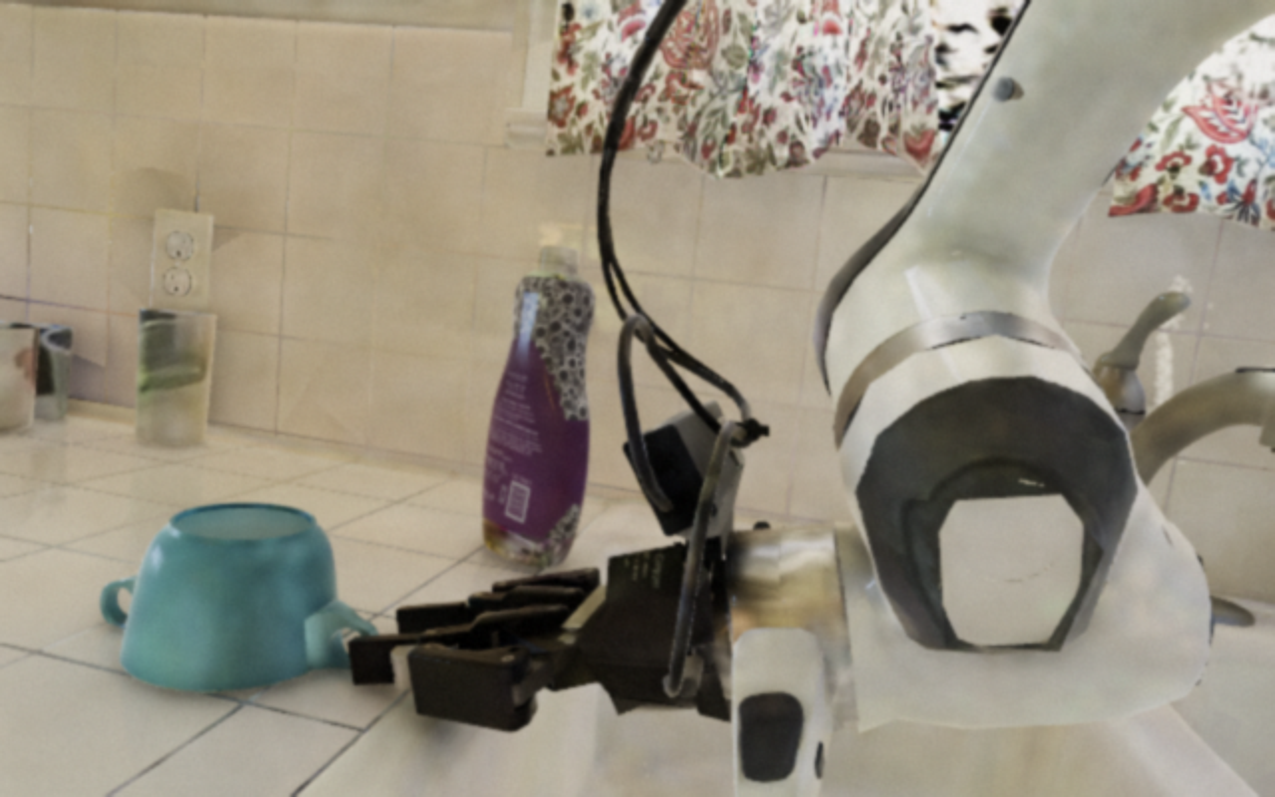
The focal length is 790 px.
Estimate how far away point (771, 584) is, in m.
0.32
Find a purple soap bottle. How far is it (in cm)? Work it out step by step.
Position in the image: (552, 413)
Edges: (526, 565), (558, 247)
Size in pixels = √((558 − 526)² + (565 − 247)²) = 320 px
Real size ≈ 22.9 cm
Depth = focal length × real size / size in pixels = 790 × 22.9 / 320 = 56.5 cm
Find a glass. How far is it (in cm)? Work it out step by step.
Position in the image: (162, 333)
Edges: (173, 444), (177, 311)
Size in pixels = √((177 − 173)² + (444 − 311)²) = 133 px
Real size ≈ 13.6 cm
Depth = focal length × real size / size in pixels = 790 × 13.6 / 133 = 80.8 cm
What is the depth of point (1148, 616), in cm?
28.0
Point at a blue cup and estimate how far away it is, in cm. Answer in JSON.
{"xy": [214, 568], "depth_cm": 35.0}
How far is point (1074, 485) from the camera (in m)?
0.24
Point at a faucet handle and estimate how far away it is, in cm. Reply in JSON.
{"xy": [1112, 383], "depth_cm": 63.1}
